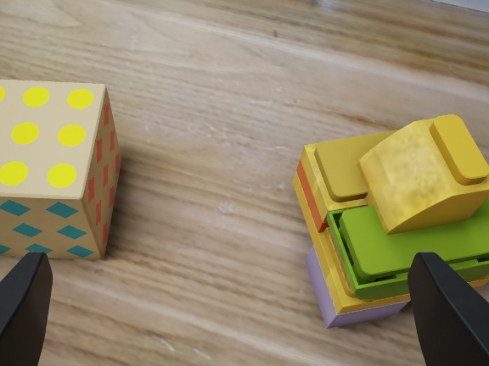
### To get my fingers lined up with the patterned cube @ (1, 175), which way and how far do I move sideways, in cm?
8 cm to the left

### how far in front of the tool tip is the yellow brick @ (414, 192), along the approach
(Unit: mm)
~53 mm

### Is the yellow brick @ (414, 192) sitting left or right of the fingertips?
Right

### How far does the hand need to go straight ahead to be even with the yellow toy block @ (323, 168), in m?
~0.08 m

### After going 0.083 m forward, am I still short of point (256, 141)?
Yes

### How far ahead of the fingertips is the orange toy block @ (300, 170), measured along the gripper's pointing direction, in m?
~0.09 m

